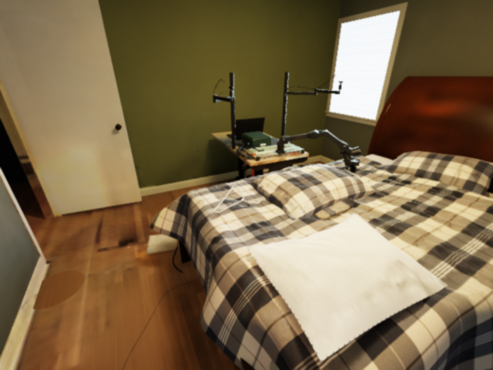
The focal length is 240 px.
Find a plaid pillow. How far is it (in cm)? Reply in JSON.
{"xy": [299, 185], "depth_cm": 148.0}
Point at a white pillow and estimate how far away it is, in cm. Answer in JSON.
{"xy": [310, 274], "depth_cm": 83.9}
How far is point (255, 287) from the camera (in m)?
0.904
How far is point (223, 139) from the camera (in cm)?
263.1
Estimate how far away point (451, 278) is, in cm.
95.5
